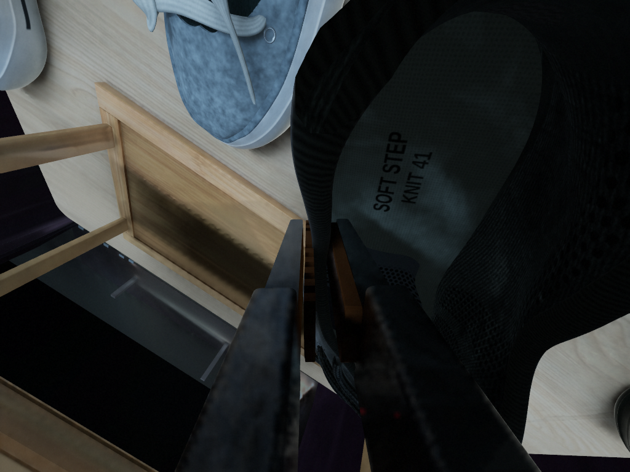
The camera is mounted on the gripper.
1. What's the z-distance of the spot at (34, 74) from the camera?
20.6cm
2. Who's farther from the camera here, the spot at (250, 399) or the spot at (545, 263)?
The spot at (545, 263)
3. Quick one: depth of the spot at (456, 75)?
6.3cm
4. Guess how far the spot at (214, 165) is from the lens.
19.6cm
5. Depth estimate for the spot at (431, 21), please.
1.2cm
